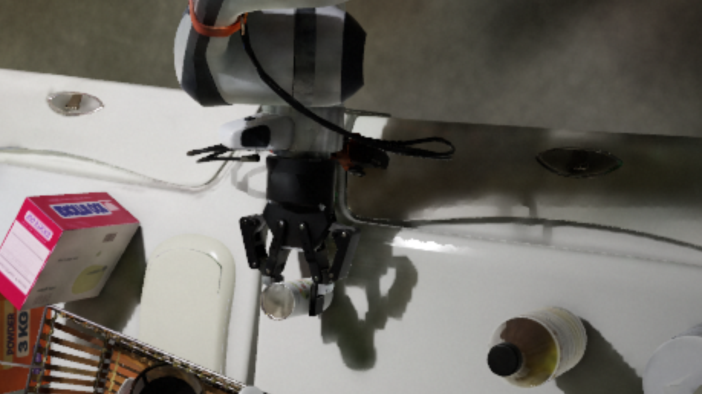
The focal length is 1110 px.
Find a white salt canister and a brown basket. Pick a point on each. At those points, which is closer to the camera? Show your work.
White salt canister: at (295, 301), depth ≈ 117.4 cm
Brown basket: at (139, 359), depth ≈ 139.1 cm
Depths: 117.4 < 139.1
Answer: white salt canister
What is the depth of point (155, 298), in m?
1.379
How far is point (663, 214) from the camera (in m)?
1.136
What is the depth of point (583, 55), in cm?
202.0
